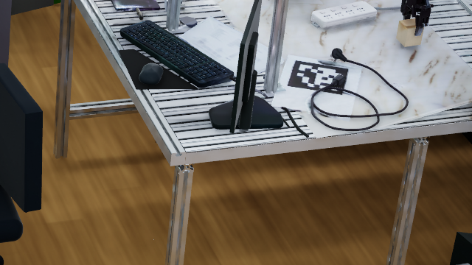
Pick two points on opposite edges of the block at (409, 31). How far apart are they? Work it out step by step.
True size ≈ 9.0 cm
Edge pixels: (407, 46), (412, 18)
Apparent size = √((412 − 407)² + (46 − 18)²) = 28 px
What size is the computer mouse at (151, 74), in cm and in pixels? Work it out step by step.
True size ≈ 6.1 cm
Edge pixels: (141, 70), (160, 78)
Apparent size = √((160 − 141)² + (78 − 70)²) = 21 px
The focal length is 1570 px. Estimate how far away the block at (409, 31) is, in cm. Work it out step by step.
Distance from the camera = focal length × true size ÷ apparent size = 1570 × 9.0 ÷ 28 = 504.6 cm
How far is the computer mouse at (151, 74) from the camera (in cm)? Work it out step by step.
Distance from the camera = focal length × true size ÷ apparent size = 1570 × 6.1 ÷ 21 = 456.0 cm
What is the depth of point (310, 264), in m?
5.009
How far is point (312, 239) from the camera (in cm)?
512.9
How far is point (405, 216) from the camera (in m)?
4.526
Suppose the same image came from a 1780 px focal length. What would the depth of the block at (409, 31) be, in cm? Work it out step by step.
Distance from the camera = focal length × true size ÷ apparent size = 1780 × 9.0 ÷ 28 = 572.1 cm
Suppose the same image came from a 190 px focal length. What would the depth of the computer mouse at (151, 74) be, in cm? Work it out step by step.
Distance from the camera = focal length × true size ÷ apparent size = 190 × 6.1 ÷ 21 = 55.2 cm
